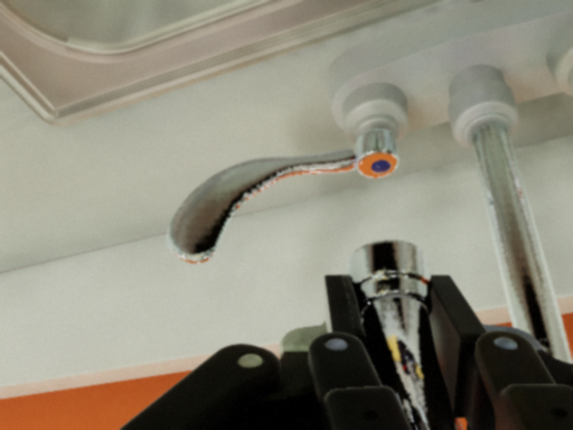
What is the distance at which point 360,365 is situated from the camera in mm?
118

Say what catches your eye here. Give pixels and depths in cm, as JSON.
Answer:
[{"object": "faucet handle", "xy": [187, 228], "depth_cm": 28.6}]

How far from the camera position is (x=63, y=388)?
1.387 ft

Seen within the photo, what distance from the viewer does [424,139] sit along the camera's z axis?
1.203ft

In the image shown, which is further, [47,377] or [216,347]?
[47,377]

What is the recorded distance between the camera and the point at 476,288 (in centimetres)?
32.8

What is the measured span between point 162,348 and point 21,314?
0.466 ft

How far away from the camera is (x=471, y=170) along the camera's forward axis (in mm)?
375

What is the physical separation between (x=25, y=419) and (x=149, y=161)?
20.4 cm

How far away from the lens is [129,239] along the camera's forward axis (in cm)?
45.7

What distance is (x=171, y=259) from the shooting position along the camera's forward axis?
1.416 feet

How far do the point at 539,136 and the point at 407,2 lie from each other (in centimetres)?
13.1

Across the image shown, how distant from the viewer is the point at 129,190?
412 mm

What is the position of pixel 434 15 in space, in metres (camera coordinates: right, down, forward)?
(0.073, -0.099, 0.298)

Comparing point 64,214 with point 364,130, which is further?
point 64,214

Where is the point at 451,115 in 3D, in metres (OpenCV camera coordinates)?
(0.079, -0.048, 0.289)

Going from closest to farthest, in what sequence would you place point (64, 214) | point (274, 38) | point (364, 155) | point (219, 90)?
1. point (364, 155)
2. point (274, 38)
3. point (219, 90)
4. point (64, 214)

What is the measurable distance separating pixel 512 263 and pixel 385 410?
0.500ft
